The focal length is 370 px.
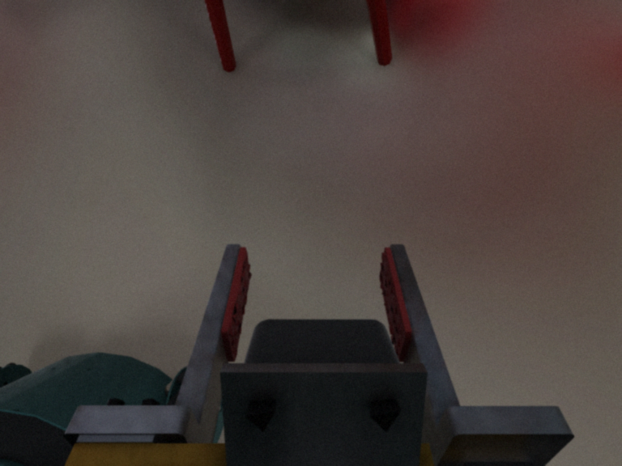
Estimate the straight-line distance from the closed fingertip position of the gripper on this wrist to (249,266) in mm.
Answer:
26

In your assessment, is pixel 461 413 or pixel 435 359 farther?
pixel 435 359

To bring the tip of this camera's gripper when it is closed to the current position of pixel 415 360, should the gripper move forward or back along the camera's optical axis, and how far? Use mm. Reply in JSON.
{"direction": "back", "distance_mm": 40}

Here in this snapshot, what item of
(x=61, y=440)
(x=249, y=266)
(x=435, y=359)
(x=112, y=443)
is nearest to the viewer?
(x=112, y=443)

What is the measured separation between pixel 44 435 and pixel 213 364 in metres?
0.550

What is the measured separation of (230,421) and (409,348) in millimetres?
76

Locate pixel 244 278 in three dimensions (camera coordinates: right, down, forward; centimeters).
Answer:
(-2.5, 1.7, 13.7)

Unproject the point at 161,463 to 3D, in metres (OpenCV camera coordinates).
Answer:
(-0.030, 0.047, 0.074)

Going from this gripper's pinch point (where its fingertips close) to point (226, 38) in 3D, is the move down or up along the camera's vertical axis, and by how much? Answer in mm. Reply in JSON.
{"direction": "up", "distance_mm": 343}

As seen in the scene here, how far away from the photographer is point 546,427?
0.257ft

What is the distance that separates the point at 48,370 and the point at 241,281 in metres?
0.686

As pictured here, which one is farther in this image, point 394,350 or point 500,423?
point 500,423

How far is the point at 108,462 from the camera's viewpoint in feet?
0.244

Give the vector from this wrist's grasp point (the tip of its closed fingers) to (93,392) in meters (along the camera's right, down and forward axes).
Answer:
(-0.335, 0.233, 0.415)

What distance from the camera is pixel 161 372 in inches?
26.78

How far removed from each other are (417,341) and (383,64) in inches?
26.63

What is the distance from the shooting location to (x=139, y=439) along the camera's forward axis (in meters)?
0.077

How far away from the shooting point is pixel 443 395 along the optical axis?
9.4 centimetres

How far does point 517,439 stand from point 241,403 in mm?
66

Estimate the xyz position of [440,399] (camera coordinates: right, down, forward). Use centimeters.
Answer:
(3.3, 4.2, 9.3)

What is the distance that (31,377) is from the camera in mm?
601

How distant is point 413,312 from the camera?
0.115 m

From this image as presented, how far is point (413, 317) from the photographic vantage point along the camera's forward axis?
4.47 inches

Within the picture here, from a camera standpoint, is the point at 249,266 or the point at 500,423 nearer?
the point at 500,423

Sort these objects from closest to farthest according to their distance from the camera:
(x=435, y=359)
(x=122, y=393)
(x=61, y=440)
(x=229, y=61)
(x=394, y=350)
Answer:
(x=394, y=350)
(x=435, y=359)
(x=61, y=440)
(x=122, y=393)
(x=229, y=61)

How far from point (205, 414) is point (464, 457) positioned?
0.064 metres

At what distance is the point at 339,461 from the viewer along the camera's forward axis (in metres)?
0.051
